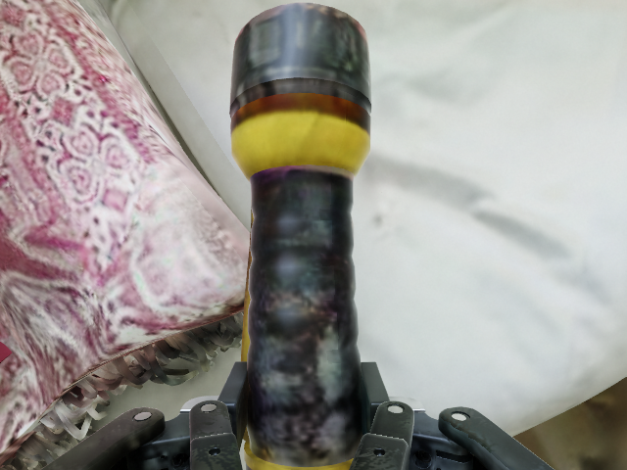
### What depth would a depth sensor at the camera report for point column 288, row 406? Give it in m. Leave out the unit.
0.152

### Camera distance of point column 81, row 169? Give it in m. Leave out the unit.
0.262

### I'm checking: point column 67, row 164 further than 0.1 m from the camera?
Yep.

